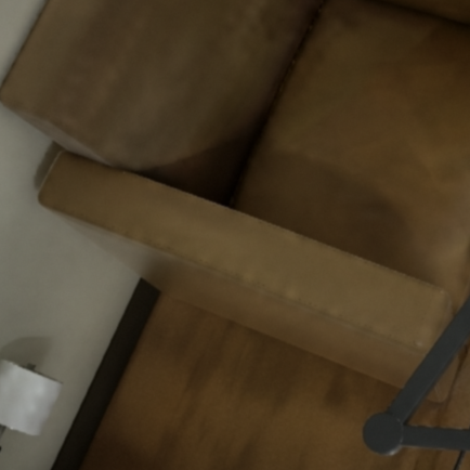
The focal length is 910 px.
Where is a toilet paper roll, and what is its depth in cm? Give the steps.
Pixel: (17, 396)
Opposite edges: (5, 426), (32, 370)
Size in the image = √((32 - 5)² + (426 - 370)²) = 62 px
Physical size ≈ 10.3 cm
Distance from the camera = focal length × physical size / size in the image = 910 × 10.3 / 62 = 151.2 cm
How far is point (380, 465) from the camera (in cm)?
199.9
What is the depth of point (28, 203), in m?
1.583
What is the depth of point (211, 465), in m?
2.053
